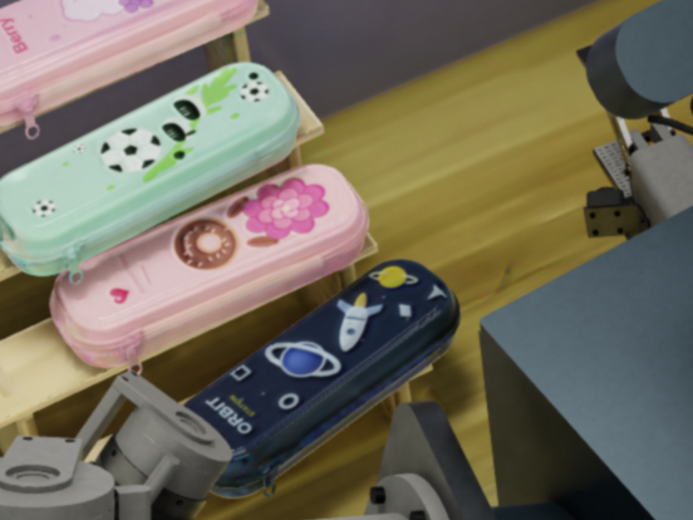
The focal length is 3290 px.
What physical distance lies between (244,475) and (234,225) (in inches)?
6.68

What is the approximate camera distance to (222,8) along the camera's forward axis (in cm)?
217.0

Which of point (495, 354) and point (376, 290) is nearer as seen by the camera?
point (495, 354)

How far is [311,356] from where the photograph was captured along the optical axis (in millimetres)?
2177

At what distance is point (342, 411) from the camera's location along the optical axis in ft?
7.099

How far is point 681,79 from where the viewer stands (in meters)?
1.428

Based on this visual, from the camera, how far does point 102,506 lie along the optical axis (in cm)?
146.0

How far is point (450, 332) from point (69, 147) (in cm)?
28.3

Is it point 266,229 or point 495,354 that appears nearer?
point 495,354

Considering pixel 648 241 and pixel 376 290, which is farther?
pixel 376 290

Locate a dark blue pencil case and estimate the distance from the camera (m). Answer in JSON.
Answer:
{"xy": [260, 431], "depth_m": 2.137}

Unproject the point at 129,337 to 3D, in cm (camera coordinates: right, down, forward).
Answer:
(-14.1, 5.0, 214.5)

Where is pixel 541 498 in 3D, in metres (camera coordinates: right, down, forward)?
(0.094, 0.115, 1.592)

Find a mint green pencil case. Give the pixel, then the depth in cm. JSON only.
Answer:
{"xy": [106, 192], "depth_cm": 212.9}

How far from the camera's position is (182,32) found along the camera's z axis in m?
2.164

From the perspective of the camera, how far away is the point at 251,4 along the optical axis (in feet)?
7.154

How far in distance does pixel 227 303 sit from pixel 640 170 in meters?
0.288

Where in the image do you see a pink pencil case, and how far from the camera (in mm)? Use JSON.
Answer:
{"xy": [155, 298], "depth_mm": 2145}

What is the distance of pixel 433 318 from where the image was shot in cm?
219.2

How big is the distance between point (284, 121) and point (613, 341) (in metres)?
0.665
